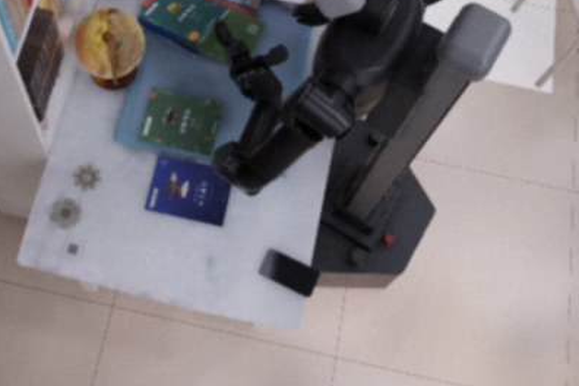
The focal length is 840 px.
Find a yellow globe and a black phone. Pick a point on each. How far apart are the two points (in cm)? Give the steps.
Yellow globe: at (119, 51), depth ≈ 228.8 cm
Black phone: at (284, 266), depth ≈ 229.0 cm
Gap in the image plane ≈ 73.8 cm
Depth gap = 229.0 − 228.8 = 0.2 cm
Straight-line distance = √(gap in the image plane² + depth gap²) = √(73.8² + 0.2²) = 73.8 cm
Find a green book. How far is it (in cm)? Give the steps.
Pixel: (173, 119)
Opposite edges: (145, 112), (217, 129)
Size in pixels = √((217 − 145)² + (129 − 112)²) = 74 px
True size ≈ 21.8 cm
Distance from the camera = focal length × true size / size in pixels = 840 × 21.8 / 74 = 247.5 cm
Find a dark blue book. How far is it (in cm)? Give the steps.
Pixel: (174, 177)
Opposite edges: (152, 181), (227, 199)
Size in pixels = √((227 − 152)² + (199 − 181)²) = 77 px
True size ≈ 21.9 cm
Distance from the camera = focal length × true size / size in pixels = 840 × 21.9 / 77 = 238.9 cm
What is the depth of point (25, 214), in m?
3.040
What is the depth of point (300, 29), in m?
2.600
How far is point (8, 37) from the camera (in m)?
1.826
